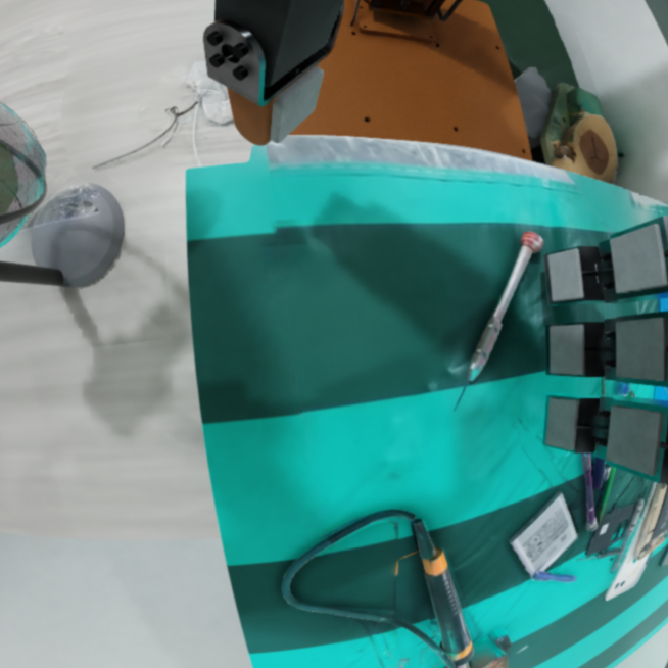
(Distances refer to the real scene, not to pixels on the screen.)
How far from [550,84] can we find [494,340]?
1119 millimetres

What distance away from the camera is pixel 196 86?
806 millimetres

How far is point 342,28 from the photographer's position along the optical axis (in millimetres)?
592

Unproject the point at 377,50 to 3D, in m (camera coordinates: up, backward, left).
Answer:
(0.573, -0.610, -0.096)

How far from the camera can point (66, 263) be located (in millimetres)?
756

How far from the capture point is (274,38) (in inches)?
2.67

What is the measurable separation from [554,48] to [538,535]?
128.2cm

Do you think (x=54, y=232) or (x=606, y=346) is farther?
(x=54, y=232)

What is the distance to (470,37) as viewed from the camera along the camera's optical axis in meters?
0.648

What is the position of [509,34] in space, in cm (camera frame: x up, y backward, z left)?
(91.1, -80.4, -54.3)

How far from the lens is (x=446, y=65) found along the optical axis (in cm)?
64.2

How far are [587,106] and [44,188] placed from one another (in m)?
1.202

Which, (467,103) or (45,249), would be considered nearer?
(467,103)

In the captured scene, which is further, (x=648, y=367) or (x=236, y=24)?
(x=648, y=367)

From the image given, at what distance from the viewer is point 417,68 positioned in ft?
2.065

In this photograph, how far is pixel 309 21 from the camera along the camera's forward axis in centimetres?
7.1

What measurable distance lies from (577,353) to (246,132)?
0.184 m

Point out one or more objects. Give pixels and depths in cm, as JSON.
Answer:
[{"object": "soldering iron cord", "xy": [438, 650], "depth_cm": 18.6}, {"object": "screwdriver", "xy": [490, 335], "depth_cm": 19.5}, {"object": "white phone battery", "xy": [540, 530], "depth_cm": 22.5}]
